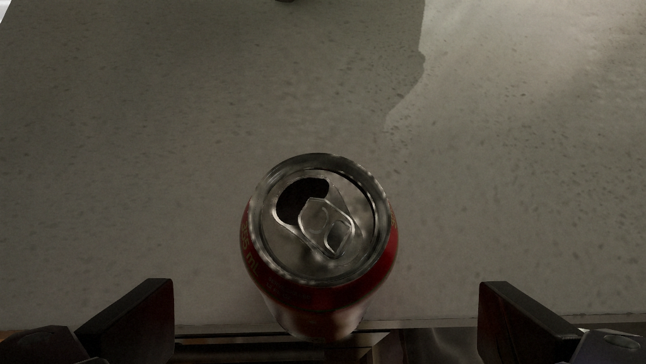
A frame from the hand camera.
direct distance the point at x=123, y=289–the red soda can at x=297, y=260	168 millimeters
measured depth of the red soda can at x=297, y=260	147 millimeters
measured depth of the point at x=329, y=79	341 millimeters
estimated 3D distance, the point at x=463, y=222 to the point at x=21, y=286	293 millimeters
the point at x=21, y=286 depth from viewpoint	260 millimeters
